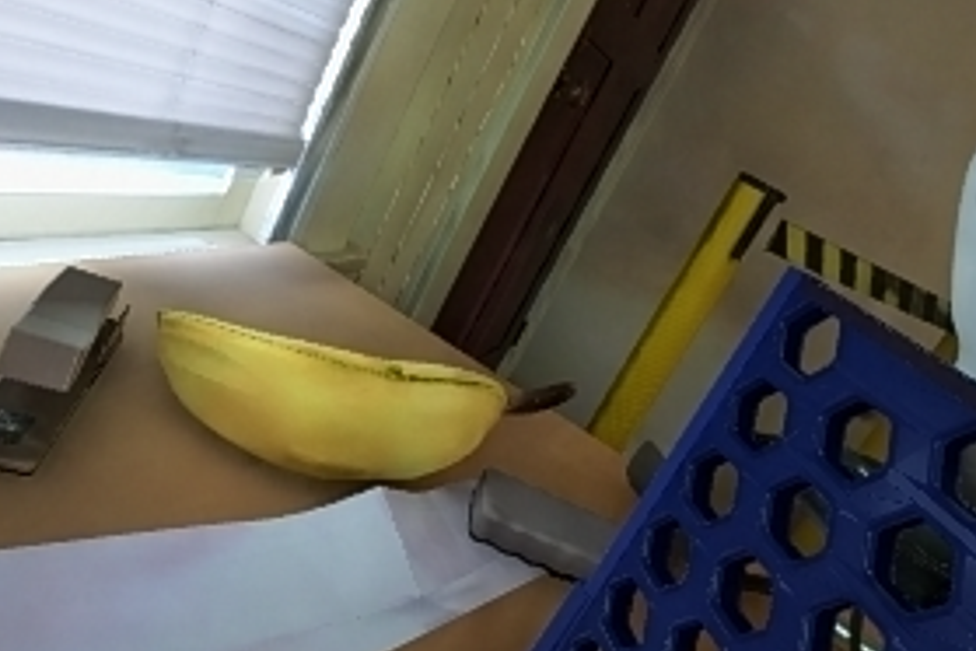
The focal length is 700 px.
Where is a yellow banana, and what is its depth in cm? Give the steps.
Location: (243, 386)
Opposite edges: (344, 479), (366, 357)
Size in the image = √((366 − 344)² + (479 − 357)²) = 124 px
Real size ≈ 7.3 cm
Depth = focal length × real size / size in the image = 700 × 7.3 / 124 = 41.2 cm
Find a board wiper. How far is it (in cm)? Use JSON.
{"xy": [578, 544], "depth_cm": 44.4}
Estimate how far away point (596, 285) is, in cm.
226.2
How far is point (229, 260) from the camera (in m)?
0.612
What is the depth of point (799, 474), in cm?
22.5
